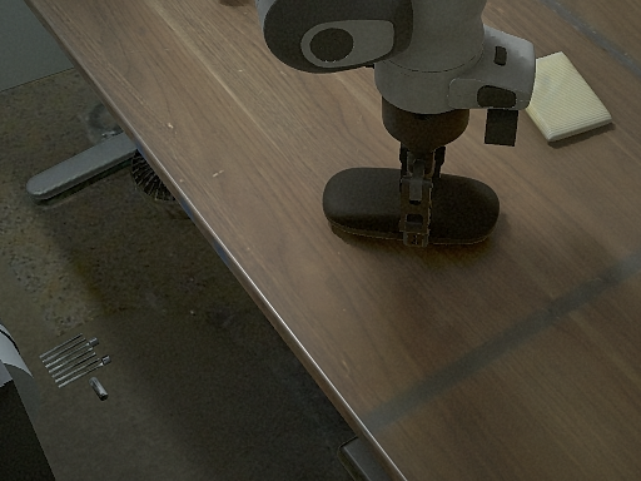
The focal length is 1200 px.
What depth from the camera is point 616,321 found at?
1.052m

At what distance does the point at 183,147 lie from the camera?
3.958ft

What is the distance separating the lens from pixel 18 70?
252.1 centimetres

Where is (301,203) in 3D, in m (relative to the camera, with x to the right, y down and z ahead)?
(-0.019, -0.036, 1.153)

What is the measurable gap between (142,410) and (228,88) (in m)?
0.915

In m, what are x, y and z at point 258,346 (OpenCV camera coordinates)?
(-0.109, 0.186, 2.105)

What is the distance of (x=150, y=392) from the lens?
2.052m

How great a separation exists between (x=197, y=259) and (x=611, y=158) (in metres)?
1.183

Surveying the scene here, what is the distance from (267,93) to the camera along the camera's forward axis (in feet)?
4.107

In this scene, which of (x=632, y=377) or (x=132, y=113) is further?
(x=132, y=113)

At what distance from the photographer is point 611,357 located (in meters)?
1.028

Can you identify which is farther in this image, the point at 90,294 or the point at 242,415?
the point at 90,294

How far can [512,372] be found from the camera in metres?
1.022

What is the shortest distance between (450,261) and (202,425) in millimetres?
1003

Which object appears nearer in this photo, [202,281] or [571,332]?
[571,332]

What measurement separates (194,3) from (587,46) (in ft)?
1.434

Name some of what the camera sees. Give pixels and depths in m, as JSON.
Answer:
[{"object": "yellow sponge", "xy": [565, 87], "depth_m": 1.219}]

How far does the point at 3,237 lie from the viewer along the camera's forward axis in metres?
2.286
